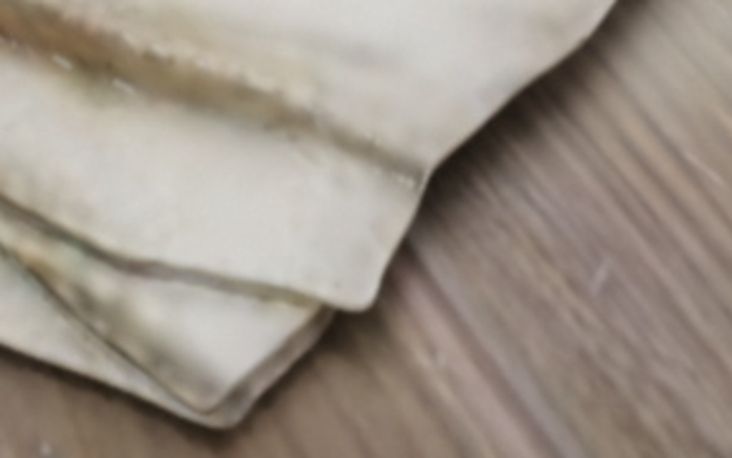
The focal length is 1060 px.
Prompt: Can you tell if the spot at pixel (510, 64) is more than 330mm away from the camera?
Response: no

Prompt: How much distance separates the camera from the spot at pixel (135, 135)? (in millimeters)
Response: Around 166mm.

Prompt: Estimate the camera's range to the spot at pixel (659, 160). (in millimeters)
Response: About 213mm.

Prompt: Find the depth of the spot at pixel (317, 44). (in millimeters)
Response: I'd estimate 174mm.

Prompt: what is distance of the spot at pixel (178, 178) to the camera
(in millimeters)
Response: 165mm from the camera.

